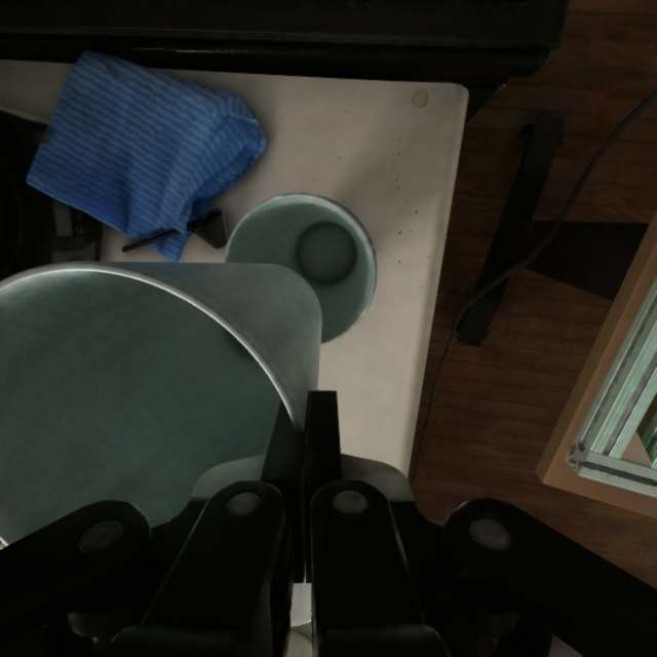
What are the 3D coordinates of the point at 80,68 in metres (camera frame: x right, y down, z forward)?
(-0.207, -0.217, 0.335)

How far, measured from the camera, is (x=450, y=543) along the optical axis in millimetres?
52

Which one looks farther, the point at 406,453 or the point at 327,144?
the point at 406,453

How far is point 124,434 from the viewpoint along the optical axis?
141 mm

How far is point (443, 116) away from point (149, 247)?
11.32 inches

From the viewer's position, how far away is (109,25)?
308mm

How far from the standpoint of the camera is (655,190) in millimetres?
1138

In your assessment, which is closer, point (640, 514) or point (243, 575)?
point (243, 575)

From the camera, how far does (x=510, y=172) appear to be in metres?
1.170

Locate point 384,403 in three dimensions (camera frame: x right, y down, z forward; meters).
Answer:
(0.056, 0.076, 0.405)

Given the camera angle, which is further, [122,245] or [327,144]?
[122,245]

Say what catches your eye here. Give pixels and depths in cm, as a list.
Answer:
- blue cloth (187, 134): 34.2 cm
- black coffee scoop (216, 228): 35.0 cm

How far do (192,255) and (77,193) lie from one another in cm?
10.5

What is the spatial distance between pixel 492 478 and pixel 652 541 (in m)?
0.589

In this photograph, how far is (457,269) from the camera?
4.096ft

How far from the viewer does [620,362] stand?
47.7 cm

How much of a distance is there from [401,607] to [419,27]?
346mm

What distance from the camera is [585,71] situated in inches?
42.75
